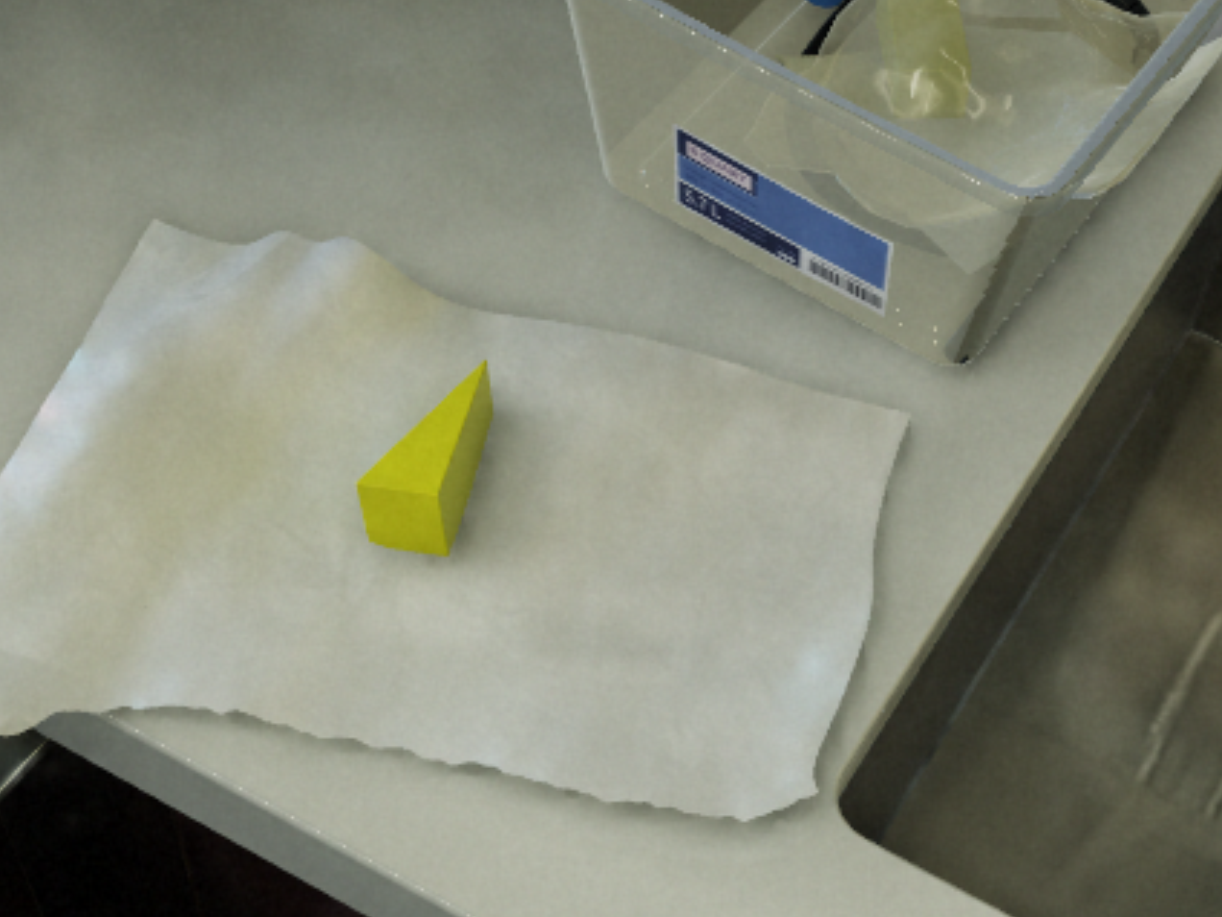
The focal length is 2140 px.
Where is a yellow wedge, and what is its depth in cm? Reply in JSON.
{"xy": [422, 465], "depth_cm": 66.1}
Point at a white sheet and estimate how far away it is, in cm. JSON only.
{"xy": [696, 523], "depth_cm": 70.3}
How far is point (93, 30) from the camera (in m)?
0.789
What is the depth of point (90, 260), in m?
0.730
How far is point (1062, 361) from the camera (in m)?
0.771
